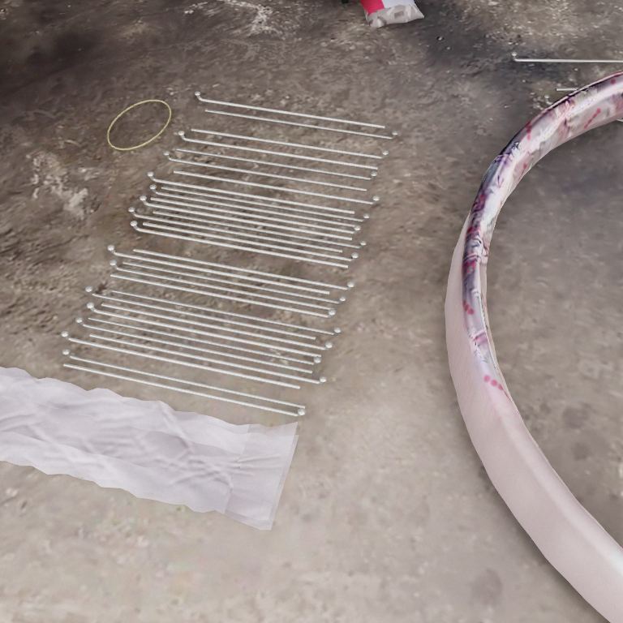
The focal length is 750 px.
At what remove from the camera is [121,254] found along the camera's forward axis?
1.735ft

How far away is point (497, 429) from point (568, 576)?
80 millimetres

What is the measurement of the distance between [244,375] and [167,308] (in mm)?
76

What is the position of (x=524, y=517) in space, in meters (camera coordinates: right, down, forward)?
(0.111, 0.108, 0.390)

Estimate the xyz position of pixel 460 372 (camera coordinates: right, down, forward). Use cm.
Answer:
(8.7, 3.6, 43.5)

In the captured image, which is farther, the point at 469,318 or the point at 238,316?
the point at 238,316

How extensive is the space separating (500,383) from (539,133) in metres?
0.208

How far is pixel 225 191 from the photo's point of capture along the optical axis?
1.836ft

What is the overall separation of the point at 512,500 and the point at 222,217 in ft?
0.928

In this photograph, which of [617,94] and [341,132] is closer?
[617,94]

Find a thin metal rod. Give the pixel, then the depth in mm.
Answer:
(351,176), 563 mm

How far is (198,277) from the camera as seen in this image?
1.688ft

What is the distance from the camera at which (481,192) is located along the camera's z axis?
475 mm

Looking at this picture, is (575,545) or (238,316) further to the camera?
(238,316)

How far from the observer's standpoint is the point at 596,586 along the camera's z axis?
360 mm

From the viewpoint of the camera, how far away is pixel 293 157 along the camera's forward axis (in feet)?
1.903

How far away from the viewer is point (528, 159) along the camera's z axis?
0.512 m

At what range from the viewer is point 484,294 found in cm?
44.7
